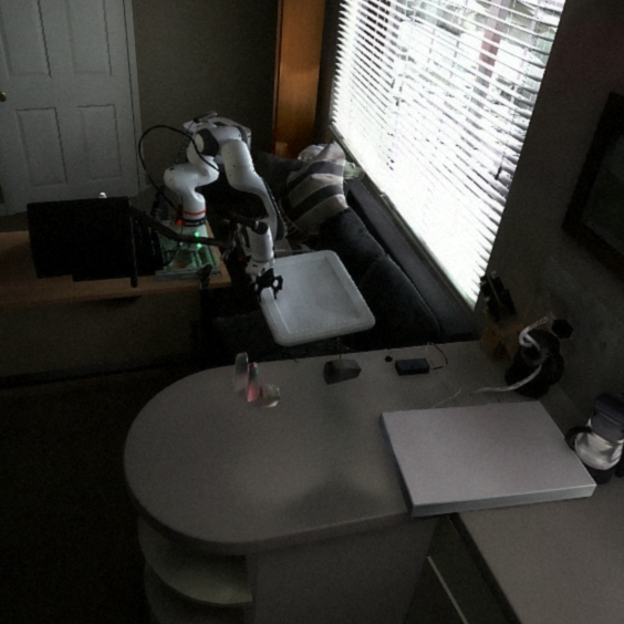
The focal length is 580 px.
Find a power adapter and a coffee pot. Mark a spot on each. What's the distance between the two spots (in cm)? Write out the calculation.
Power adapter: at (418, 368), depth ≈ 193.1 cm
Coffee pot: at (589, 448), depth ≈ 161.2 cm
Offset in the image plane ≈ 46.9 cm
Depth offset = 193.1 − 161.2 = 31.9 cm
Straight-line distance = √(offset in the image plane² + depth offset²) = √(46.9² + 31.9²) = 56.7 cm
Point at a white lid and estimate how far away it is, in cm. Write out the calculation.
Pixel: (308, 278)
Edge pixels: (261, 307), (356, 286)
Span in the image = √((356 − 261)² + (307 − 286)²) = 97 px
Physical span ≈ 41.7 cm
Depth = focal length × physical span / span in the image = 580 × 41.7 / 97 = 249.3 cm
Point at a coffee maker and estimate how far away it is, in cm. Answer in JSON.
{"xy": [609, 415], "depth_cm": 154.5}
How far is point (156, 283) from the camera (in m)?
2.54
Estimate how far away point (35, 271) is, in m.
2.44
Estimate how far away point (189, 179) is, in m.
2.53
